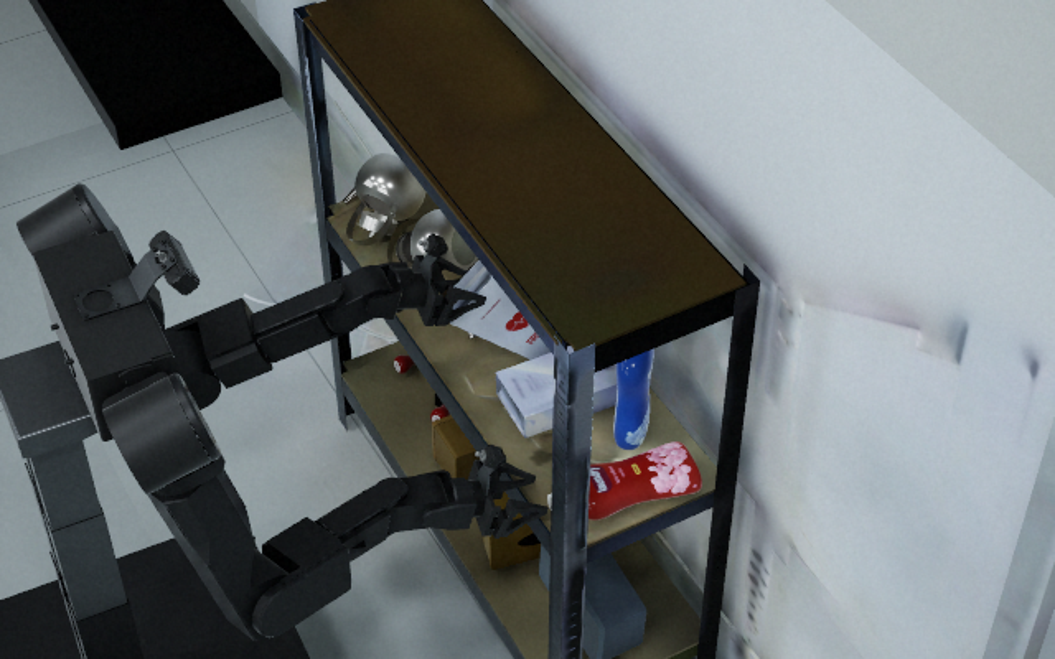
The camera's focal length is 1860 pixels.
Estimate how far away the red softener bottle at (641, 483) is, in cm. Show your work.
True size ~ 7.4 cm
Edges: (633, 456), (646, 500)
Size in the image = sqrt((646 - 633)**2 + (500 - 456)**2) = 46 px
Distance = focal length * true size / size in the image = 1860 * 7.4 / 46 = 299.2 cm
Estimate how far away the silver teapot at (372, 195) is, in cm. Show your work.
True size ~ 10.5 cm
Edges: (357, 175), (392, 221)
Size in the image = sqrt((392 - 357)**2 + (221 - 175)**2) = 58 px
Distance = focal length * true size / size in the image = 1860 * 10.5 / 58 = 336.7 cm
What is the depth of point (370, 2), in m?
3.06
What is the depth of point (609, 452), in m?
2.95
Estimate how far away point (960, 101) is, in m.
2.11
